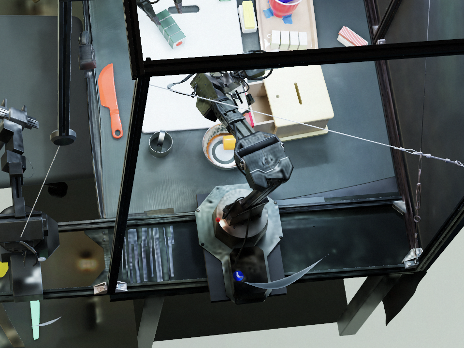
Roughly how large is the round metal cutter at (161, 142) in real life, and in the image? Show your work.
Real size ~ 6.4 cm
Opposite edges: (149, 151), (171, 137)
Size in the image = sqrt((171 - 149)**2 + (151 - 137)**2) = 26 px
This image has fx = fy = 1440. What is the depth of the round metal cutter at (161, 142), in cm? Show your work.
Depth = focal length * real size / size in the image = 1440 * 6.4 / 26 = 354.5 cm
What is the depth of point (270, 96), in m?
3.524
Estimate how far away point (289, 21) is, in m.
3.723
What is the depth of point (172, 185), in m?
3.525
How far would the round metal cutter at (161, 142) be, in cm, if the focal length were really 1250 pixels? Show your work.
Depth = focal length * real size / size in the image = 1250 * 6.4 / 26 = 307.7 cm
